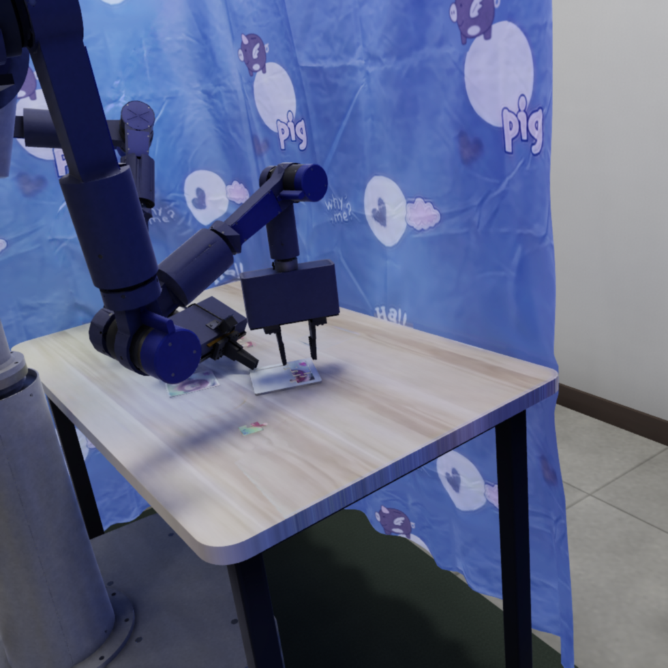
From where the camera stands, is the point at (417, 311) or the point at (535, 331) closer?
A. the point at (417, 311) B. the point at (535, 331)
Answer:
B. the point at (535, 331)
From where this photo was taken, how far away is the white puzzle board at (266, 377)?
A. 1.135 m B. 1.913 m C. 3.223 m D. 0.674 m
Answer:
A. 1.135 m
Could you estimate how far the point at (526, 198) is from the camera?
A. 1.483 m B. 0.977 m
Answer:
B. 0.977 m
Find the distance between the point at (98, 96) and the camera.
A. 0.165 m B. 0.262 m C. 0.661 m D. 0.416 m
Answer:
C. 0.661 m
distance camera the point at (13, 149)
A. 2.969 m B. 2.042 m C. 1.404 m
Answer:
C. 1.404 m
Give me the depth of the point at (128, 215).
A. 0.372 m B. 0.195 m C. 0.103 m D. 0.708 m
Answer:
D. 0.708 m
